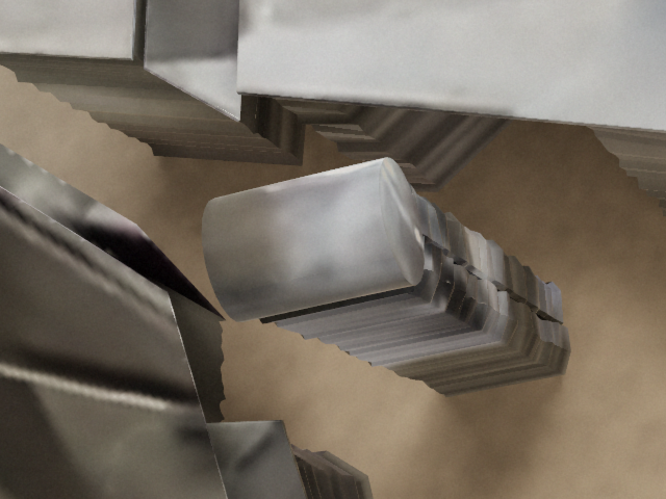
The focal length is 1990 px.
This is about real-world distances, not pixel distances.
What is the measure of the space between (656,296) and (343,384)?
0.331 feet

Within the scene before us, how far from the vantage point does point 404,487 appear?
60.9cm

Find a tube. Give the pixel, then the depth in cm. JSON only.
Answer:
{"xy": [254, 229], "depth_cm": 44.7}

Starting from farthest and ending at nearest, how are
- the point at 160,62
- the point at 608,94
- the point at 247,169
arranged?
the point at 247,169, the point at 160,62, the point at 608,94

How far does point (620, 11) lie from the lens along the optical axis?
1.606 ft

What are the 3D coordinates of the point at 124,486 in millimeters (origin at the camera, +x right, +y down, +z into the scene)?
(-54, 61, 515)

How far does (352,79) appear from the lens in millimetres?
501

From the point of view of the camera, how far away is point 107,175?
0.66m

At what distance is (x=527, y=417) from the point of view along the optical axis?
600 millimetres

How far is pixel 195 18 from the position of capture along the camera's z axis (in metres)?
0.52

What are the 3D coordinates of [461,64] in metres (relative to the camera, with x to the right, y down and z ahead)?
(0.032, -0.046, 0.495)

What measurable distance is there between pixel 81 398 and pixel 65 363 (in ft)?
0.04

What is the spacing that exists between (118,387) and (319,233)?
0.11 m

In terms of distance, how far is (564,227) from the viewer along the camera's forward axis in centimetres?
60.7

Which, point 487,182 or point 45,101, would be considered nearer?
point 487,182

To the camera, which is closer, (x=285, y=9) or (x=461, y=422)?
(x=285, y=9)

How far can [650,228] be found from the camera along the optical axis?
0.60 metres

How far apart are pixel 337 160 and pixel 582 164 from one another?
0.08m
